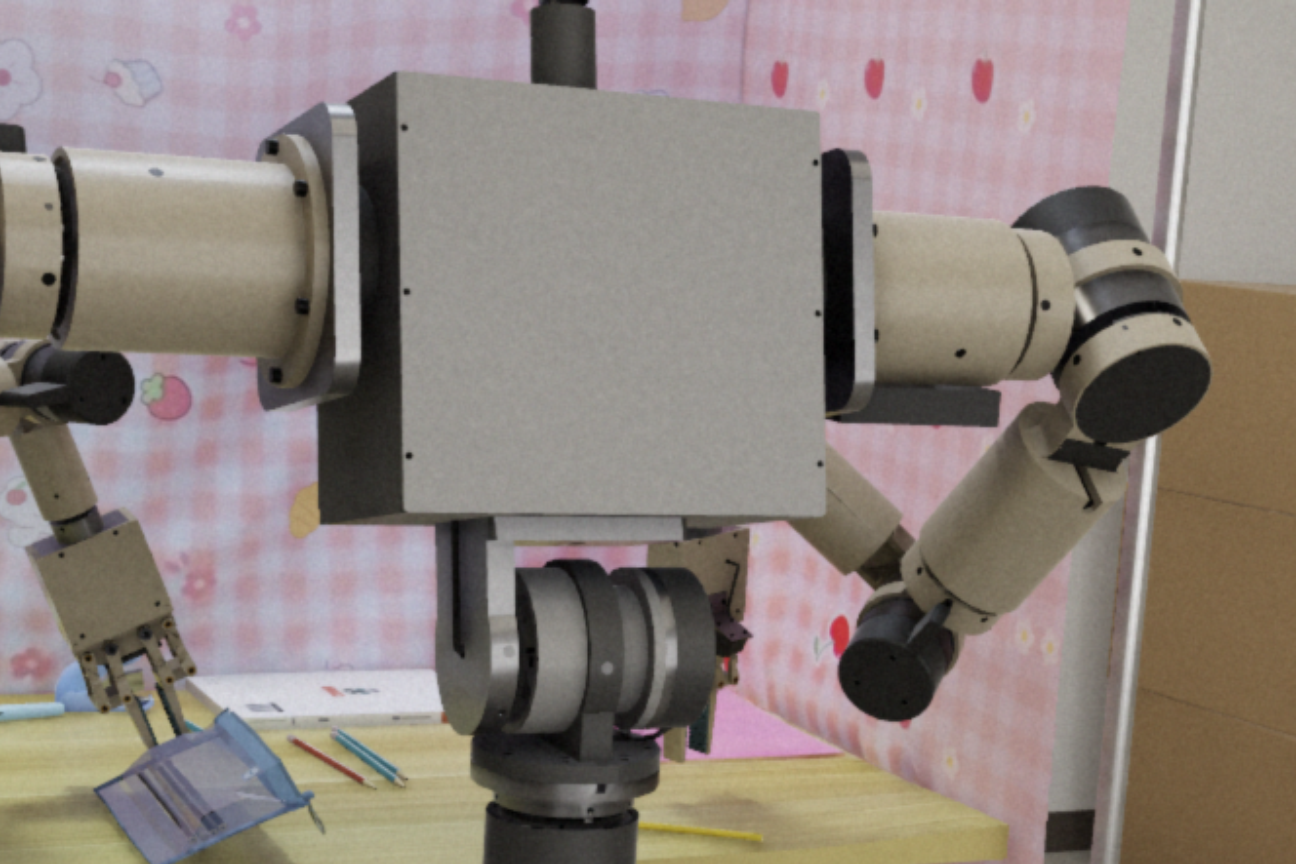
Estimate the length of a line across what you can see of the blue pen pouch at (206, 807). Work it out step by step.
Actual size ≈ 12.5 cm
Opposite edges: (134, 845), (284, 766)
Apparent size = √((284 - 134)² + (845 - 766)²) = 170 px
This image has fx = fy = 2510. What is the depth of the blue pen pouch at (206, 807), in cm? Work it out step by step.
Depth = focal length · actual size / apparent size = 2510 · 12.5 / 170 = 184.6 cm
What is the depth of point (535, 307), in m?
1.540
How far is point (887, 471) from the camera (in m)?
2.306
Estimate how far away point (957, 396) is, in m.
1.757
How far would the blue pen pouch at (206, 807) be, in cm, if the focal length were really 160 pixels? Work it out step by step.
Depth = focal length · actual size / apparent size = 160 · 12.5 / 170 = 11.8 cm
